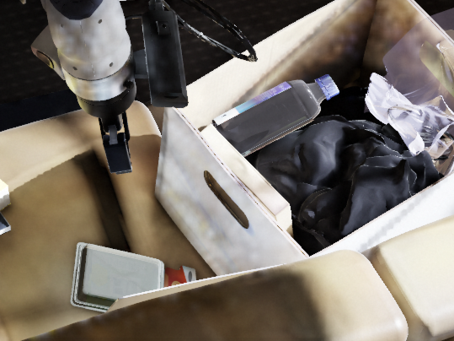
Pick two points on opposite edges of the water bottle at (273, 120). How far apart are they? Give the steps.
Real size ≈ 6.8 cm
Endpoints: (260, 94), (282, 136)
Size in pixels = √((282 - 260)² + (136 - 94)²) = 47 px
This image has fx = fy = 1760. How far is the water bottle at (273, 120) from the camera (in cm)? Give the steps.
Distance = focal length · real size / size in pixels = 1760 · 6.8 / 47 = 254.6 cm
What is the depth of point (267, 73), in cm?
253.3
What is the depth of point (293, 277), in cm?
202.4
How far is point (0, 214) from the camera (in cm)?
246.3
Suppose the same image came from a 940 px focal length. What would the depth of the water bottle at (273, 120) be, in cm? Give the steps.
Distance = focal length · real size / size in pixels = 940 · 6.8 / 47 = 136.0 cm
